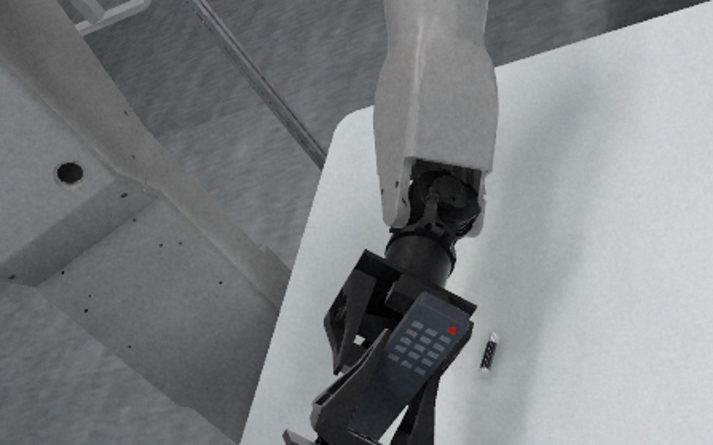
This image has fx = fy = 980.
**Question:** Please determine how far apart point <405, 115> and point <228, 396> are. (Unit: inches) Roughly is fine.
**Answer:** about 21 in

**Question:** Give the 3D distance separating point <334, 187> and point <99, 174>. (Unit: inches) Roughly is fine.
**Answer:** about 15 in

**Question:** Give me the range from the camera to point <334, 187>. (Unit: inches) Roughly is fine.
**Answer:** about 49 in

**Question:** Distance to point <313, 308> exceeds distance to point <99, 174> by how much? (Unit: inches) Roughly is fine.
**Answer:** about 6 in

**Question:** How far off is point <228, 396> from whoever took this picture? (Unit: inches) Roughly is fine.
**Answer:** about 49 in

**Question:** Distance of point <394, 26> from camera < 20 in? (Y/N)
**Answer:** N

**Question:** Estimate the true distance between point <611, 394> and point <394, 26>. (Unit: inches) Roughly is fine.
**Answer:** about 15 in

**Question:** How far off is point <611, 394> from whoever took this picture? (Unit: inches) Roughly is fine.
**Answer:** about 33 in

